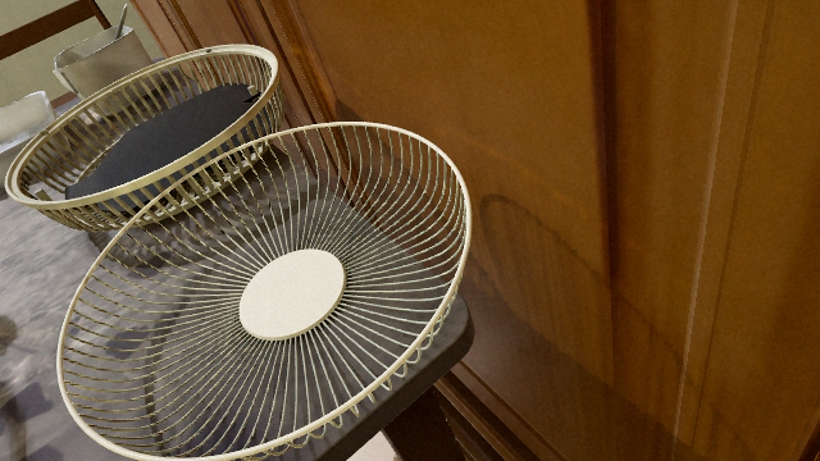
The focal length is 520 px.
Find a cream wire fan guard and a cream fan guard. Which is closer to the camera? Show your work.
Cream wire fan guard: at (272, 310), depth ~ 31.9 cm
Cream fan guard: at (81, 217), depth ~ 39.0 cm
Comparison: 31.9 < 39.0
Closer to the camera: cream wire fan guard
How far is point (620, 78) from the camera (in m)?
0.221
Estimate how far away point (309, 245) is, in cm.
36.4
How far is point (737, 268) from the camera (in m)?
0.223
